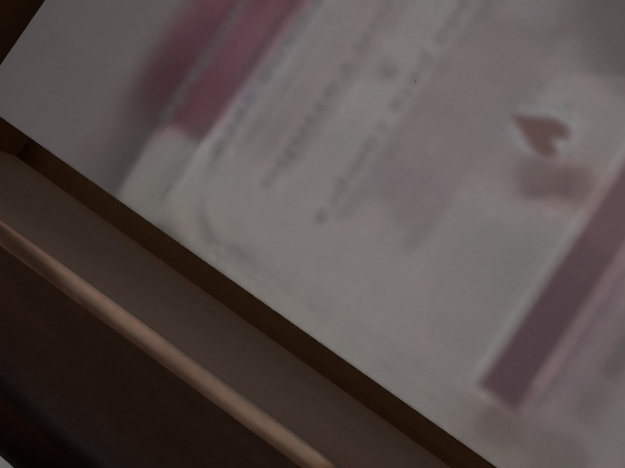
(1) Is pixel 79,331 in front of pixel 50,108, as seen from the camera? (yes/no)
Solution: Yes
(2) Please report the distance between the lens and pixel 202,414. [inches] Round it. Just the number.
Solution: 7
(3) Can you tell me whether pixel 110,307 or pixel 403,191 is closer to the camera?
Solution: pixel 110,307
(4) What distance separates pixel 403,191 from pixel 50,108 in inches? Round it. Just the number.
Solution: 3
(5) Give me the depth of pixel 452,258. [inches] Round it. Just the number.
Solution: 7
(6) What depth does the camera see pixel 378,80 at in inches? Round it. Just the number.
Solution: 7
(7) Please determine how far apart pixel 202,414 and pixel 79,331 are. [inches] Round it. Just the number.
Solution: 1
